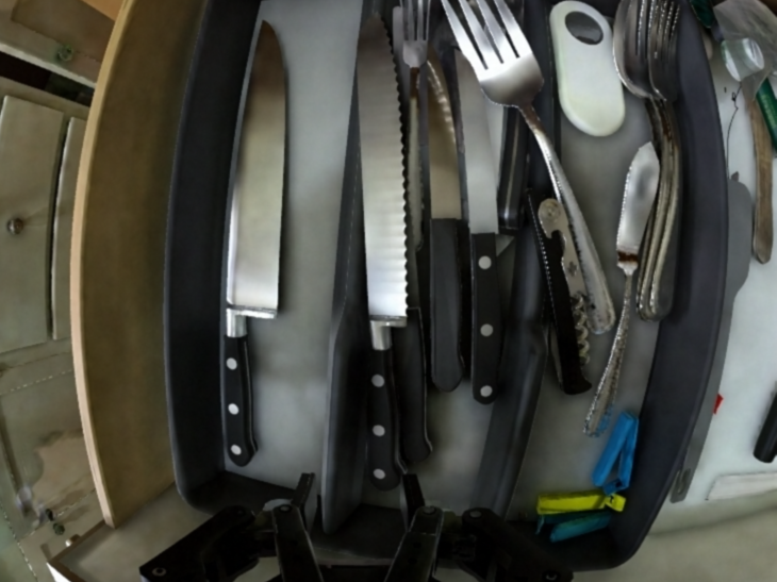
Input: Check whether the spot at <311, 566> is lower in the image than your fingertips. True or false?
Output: True
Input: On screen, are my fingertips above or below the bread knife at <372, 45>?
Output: Below
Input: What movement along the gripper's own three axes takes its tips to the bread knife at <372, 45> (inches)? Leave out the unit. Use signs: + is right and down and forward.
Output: (0.3, -10.0, 0.5)
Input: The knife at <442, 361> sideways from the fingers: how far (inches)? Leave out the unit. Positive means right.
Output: 1.9
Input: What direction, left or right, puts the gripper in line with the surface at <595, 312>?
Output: right
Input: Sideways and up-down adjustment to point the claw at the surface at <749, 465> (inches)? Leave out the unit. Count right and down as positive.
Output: (14.5, 2.6)
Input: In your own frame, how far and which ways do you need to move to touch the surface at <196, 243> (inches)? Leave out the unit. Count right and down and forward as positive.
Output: (-4.2, -5.3, 1.6)
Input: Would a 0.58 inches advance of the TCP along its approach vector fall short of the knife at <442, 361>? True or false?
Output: True
